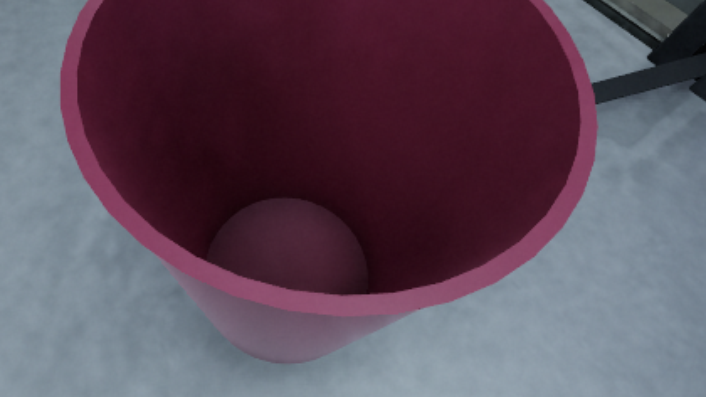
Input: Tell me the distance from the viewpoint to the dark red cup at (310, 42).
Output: ~9.8 centimeters
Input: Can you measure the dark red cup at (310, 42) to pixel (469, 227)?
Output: ~5.0 centimeters
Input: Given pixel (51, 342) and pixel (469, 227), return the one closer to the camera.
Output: pixel (469, 227)
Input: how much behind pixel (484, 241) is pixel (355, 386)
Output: ~6.2 centimeters
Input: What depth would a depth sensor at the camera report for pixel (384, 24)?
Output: ~9.2 centimeters
